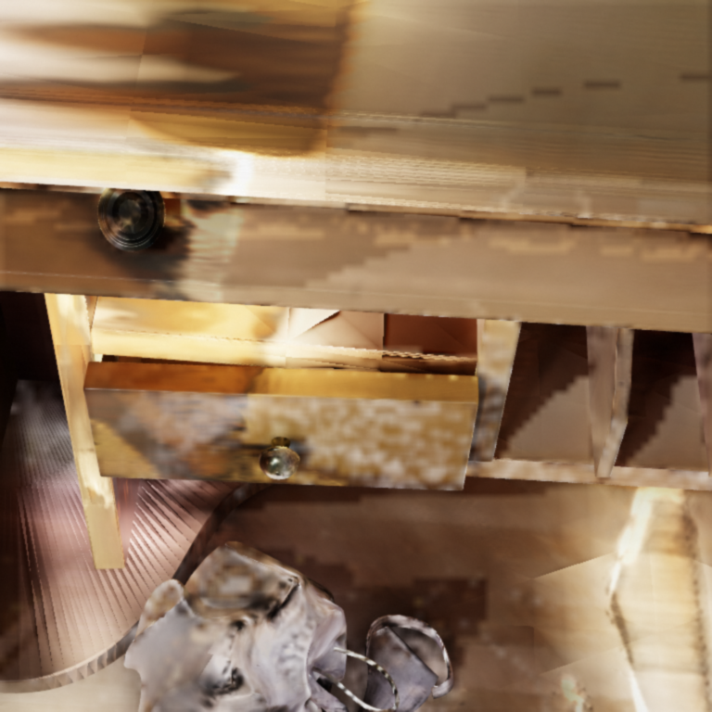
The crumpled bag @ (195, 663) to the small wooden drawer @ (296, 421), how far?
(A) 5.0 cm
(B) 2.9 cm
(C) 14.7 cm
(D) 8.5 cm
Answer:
C
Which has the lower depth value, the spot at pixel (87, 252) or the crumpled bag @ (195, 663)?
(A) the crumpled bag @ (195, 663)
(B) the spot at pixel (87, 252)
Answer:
B
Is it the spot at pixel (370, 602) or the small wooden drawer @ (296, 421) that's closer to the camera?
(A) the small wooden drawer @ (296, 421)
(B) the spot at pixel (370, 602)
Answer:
A
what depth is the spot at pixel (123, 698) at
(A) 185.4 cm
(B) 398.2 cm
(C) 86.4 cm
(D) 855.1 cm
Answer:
C
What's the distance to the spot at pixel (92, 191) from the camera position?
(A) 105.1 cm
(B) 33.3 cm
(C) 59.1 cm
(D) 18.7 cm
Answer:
C
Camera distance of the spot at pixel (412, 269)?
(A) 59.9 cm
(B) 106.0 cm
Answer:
A
